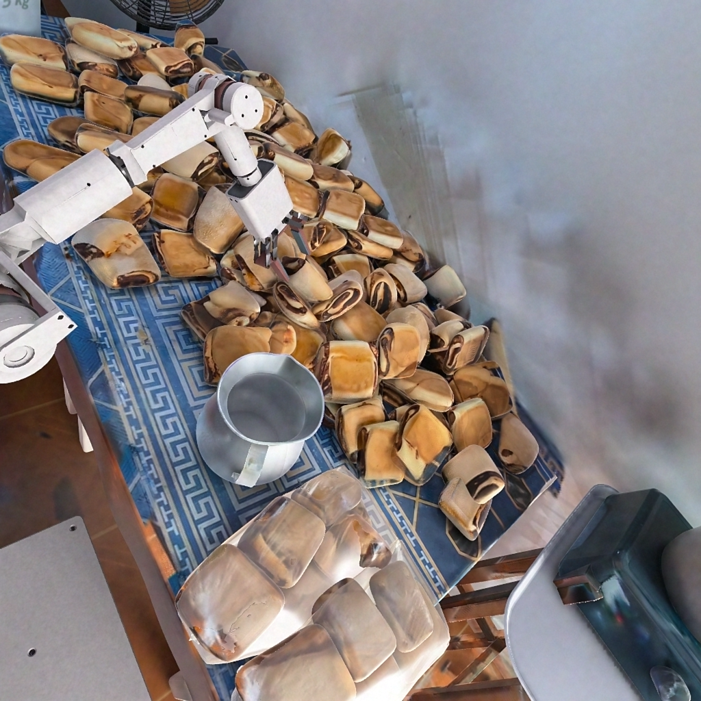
depth to the spot at x=585, y=595:
0.71 m
range the steel jug at x=261, y=430 to the rolled pastry at x=459, y=349:
0.44 m
nearest to cam (the rolled pastry at x=459, y=349|the spot at x=206, y=432):
The spot at x=206, y=432
the steel jug at x=261, y=430 depth (from camera):
0.76 m
the spot at x=332, y=486 depth estimate:
0.67 m
